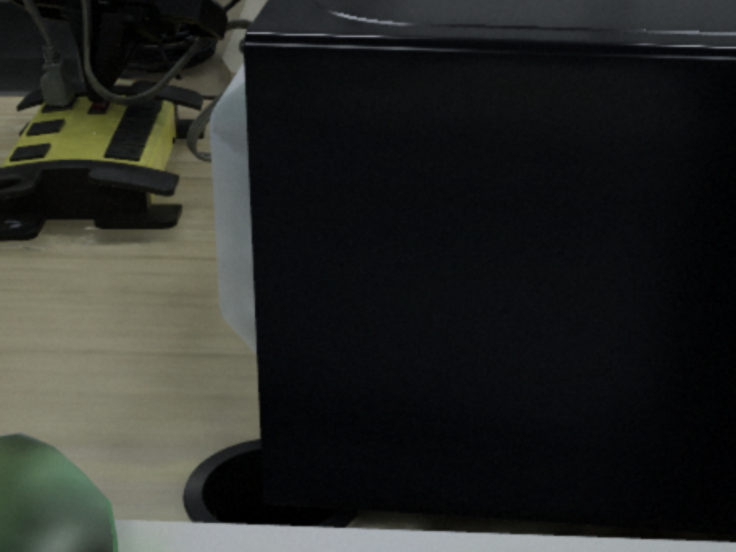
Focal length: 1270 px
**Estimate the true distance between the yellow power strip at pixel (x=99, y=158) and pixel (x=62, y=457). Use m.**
0.639 meters.

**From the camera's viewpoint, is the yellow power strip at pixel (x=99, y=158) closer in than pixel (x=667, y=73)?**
No.

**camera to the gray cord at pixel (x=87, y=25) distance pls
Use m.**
1.047 meters.

